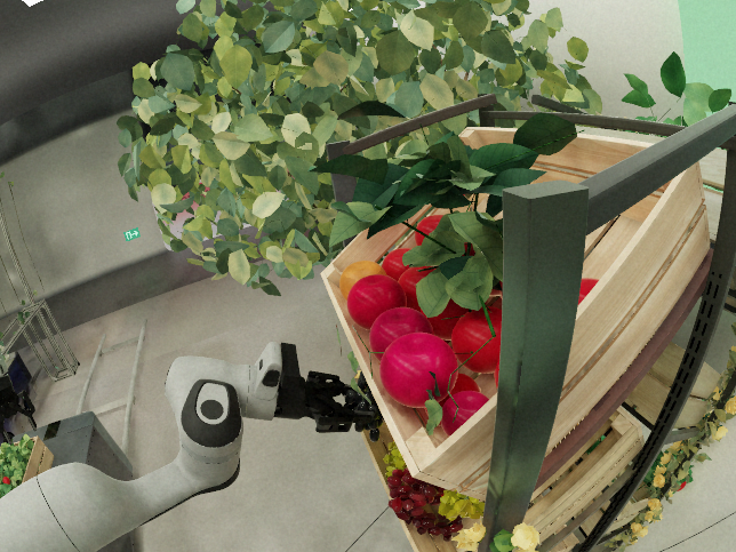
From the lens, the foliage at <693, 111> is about 44 centimeters away.
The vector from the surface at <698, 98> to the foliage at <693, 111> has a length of 5 centimeters.
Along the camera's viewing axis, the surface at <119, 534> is 28 centimeters out.
